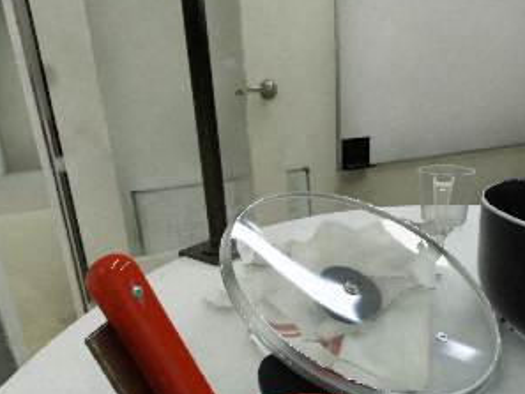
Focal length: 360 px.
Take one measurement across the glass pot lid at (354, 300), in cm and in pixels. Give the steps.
Physical size ≈ 22.4 cm
Endpoints: (222, 234), (498, 372)
Apparent size = sqrt((498 - 222)^2 + (372 - 234)^2) = 309 px
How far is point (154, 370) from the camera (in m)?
0.116
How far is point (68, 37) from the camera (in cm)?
127.4
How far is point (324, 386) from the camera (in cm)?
21.7
